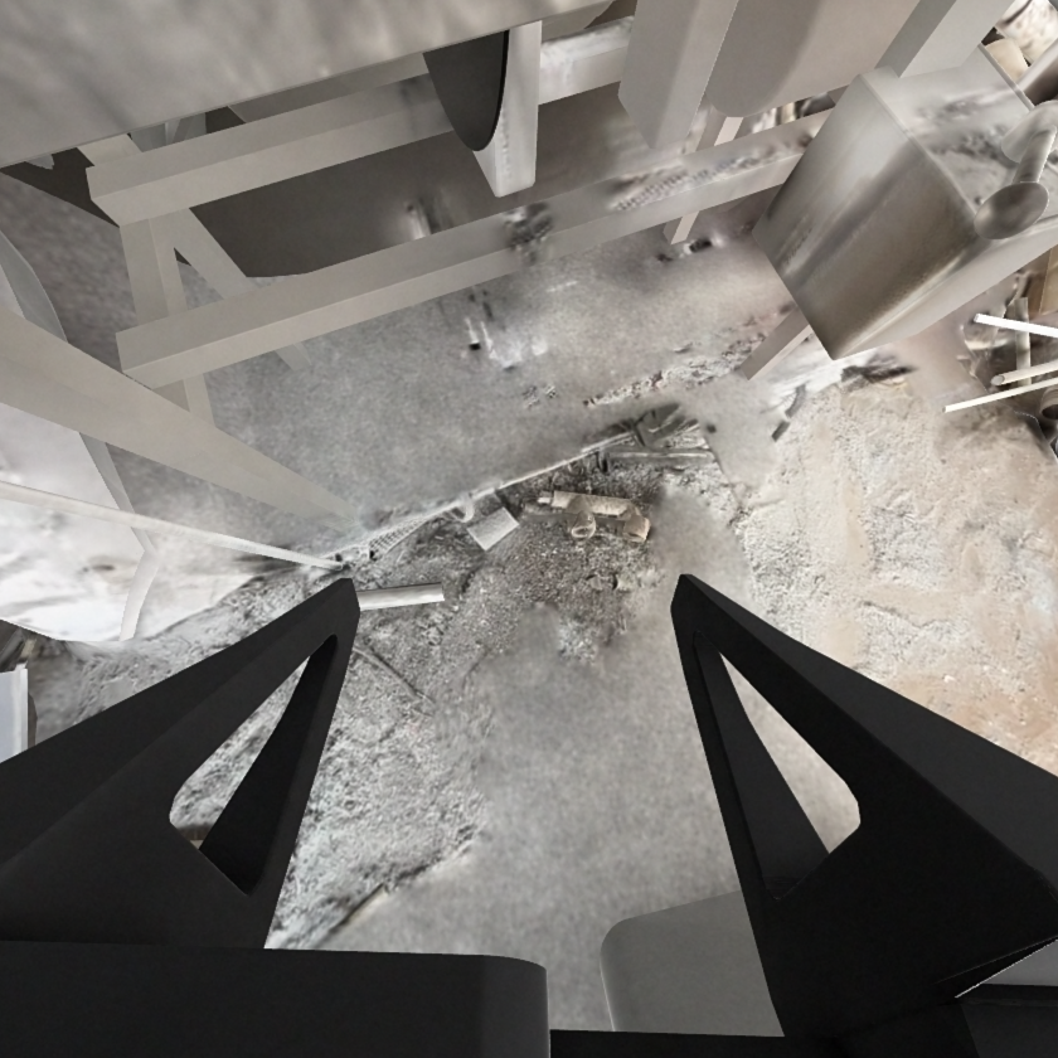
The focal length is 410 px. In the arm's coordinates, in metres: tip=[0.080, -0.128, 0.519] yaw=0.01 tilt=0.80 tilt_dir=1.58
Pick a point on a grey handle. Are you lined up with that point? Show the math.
Grey handle: at (1024, 207)
Going straight down, the gripper lands at: (514, 597)
Offset right in the image ≈ 0.229 m
Offset up in the image ≈ 0.177 m
Image right, in the arm's axes = (cos(yaw), sin(yaw)) = (cos(0.01), sin(0.01)) = (1.000, 0.010)
Image up, in the arm's axes = (-sin(yaw), cos(yaw)) = (-0.010, 1.000)
Move = offset right × image right + offset up × image up = 0.229 × (1.000, 0.010) + 0.177 × (-0.010, 1.000) = (0.227, 0.179) m
New position = tip + move = (0.080, -0.128) + (0.227, 0.179) = (0.307, 0.051) m
Distance to move = √(0.227² + 0.179²) = 0.289 m
Lined up (within 0.02 m)? 0.289 ≥ 0.02, so no
